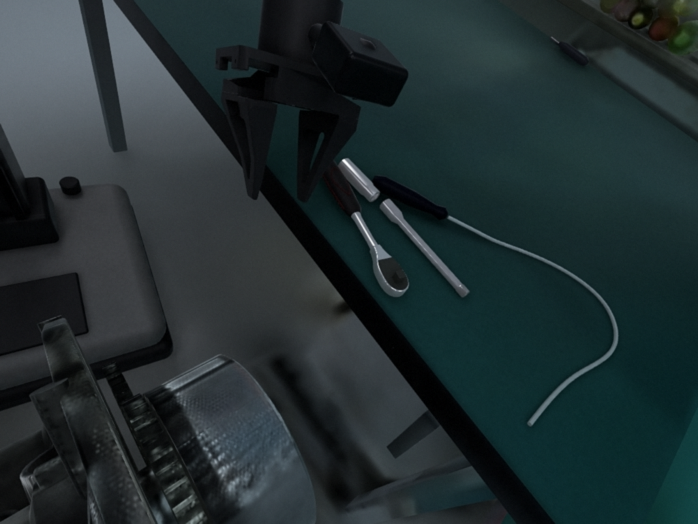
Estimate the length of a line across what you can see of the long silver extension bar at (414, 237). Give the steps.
Physical size ≈ 14.9 cm
Edges: (383, 201), (465, 295)
Apparent size = sqrt((465 - 383)^2 + (295 - 201)^2) = 125 px
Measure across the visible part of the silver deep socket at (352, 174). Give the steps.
Physical size ≈ 6.6 cm
Edges: (340, 161), (376, 198)
Apparent size = sqrt((376 - 340)^2 + (198 - 161)^2) = 52 px
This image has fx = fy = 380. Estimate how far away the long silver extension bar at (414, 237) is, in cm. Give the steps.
Distance from the camera = focal length * physical size / apparent size = 380 * 14.9 / 125 = 45.3 cm
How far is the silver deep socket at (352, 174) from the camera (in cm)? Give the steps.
Distance from the camera = focal length * physical size / apparent size = 380 * 6.6 / 52 = 48.2 cm
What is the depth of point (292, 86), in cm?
25.5
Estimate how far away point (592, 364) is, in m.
0.43
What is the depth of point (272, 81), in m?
0.25
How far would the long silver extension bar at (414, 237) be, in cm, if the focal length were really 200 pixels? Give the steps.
Distance from the camera = focal length * physical size / apparent size = 200 * 14.9 / 125 = 23.8 cm
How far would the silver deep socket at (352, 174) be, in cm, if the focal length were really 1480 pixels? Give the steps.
Distance from the camera = focal length * physical size / apparent size = 1480 * 6.6 / 52 = 187.8 cm
